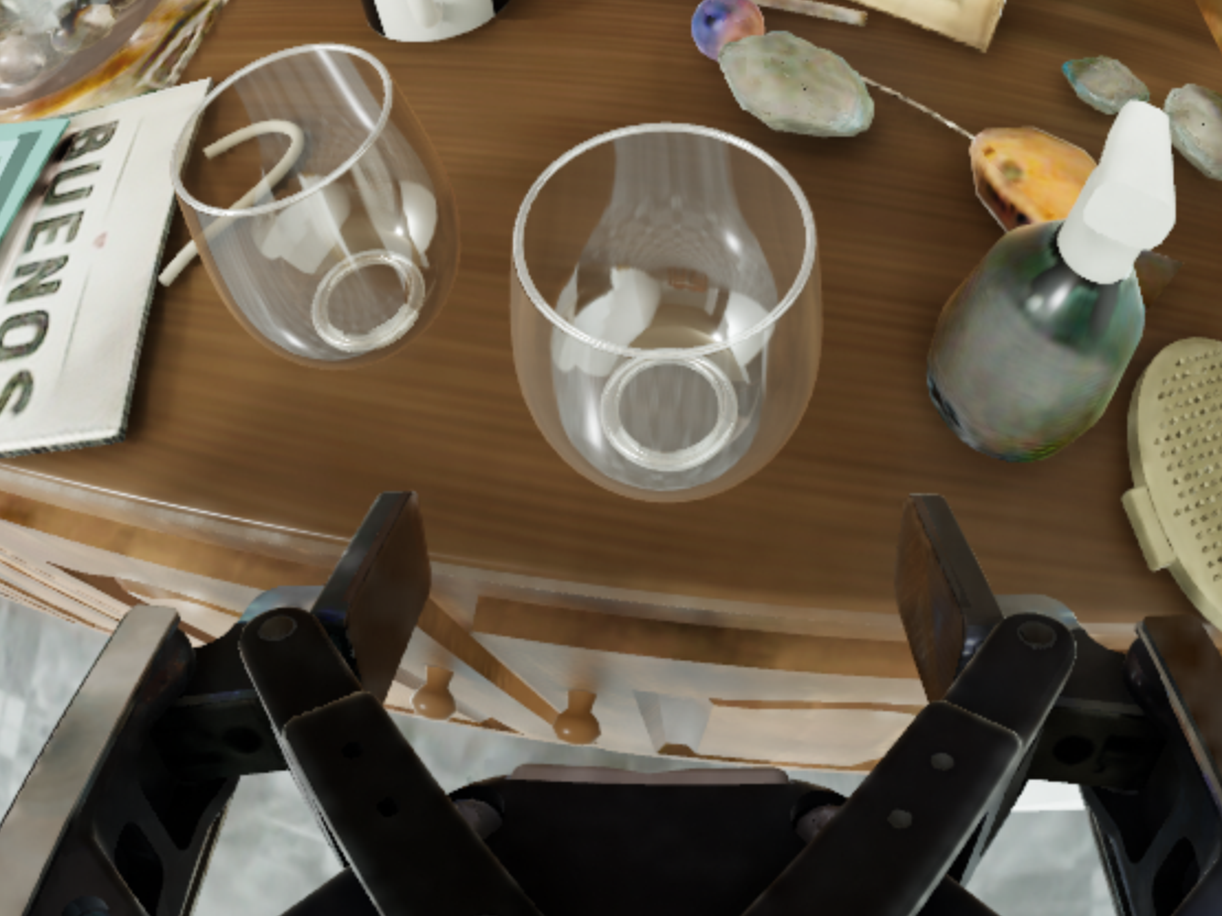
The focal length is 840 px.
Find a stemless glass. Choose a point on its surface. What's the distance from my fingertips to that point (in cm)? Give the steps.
Where the fingertips would meet: pixel (662, 502), depth: about 15.6 cm
Stemless glass: pixel (696, 371), depth: about 17.4 cm
Ahead = object depth - fingertip depth = 17.4 - 15.6 = 1.8 cm
Right of the fingertips: about 0.7 cm
Down from the fingertips: about -2.5 cm
Total distance = sqrt(ahead^2 + right^2 + down^2) = sqrt(1.8^2 + 0.7^2 + (-2.5)^2) = 3.2 cm
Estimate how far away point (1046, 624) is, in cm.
9.9
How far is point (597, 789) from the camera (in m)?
0.080
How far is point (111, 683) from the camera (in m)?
0.082
